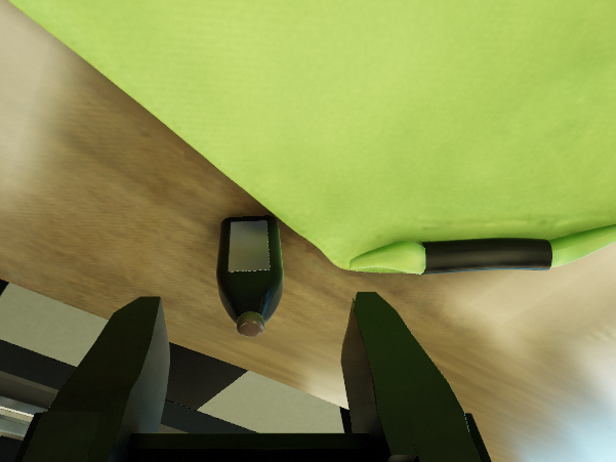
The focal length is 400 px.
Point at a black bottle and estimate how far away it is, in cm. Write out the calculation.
Location: (241, 292)
Edges: (216, 269), (282, 269)
Size in the image = 282 - 216 = 66 px
Physical size ≈ 2.1 cm
Distance = focal length × physical size / size in the image = 400 × 2.1 / 66 = 12.7 cm
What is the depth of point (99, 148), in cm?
12.9
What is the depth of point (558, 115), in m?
0.122
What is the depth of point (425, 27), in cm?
10.6
